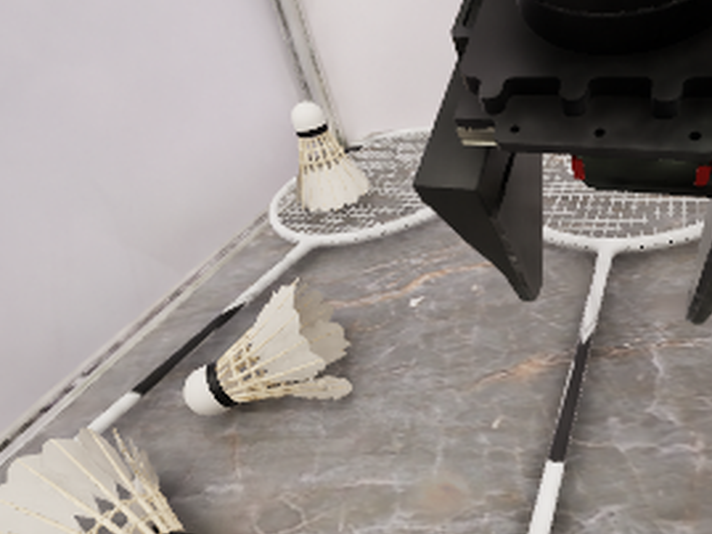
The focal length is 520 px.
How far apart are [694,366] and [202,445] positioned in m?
0.246

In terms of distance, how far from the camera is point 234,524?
0.233m

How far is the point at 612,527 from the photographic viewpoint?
0.559ft

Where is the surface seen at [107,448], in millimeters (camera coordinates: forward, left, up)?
(238, 98, -76)

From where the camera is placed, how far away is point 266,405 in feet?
0.953

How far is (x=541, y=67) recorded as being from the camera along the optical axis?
0.119m

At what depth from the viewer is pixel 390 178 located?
0.510 metres

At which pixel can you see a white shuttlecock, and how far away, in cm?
(342,173), 46.0 cm

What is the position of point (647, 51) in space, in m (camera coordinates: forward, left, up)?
(0.108, -0.065, 0.048)

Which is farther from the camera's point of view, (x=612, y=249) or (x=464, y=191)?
(x=612, y=249)

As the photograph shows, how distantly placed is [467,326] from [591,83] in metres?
0.196

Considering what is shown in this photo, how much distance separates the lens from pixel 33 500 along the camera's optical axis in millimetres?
212

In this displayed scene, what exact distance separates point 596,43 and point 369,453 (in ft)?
0.635

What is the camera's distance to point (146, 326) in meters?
0.447

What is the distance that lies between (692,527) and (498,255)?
121mm

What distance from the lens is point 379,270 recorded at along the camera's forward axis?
372 millimetres
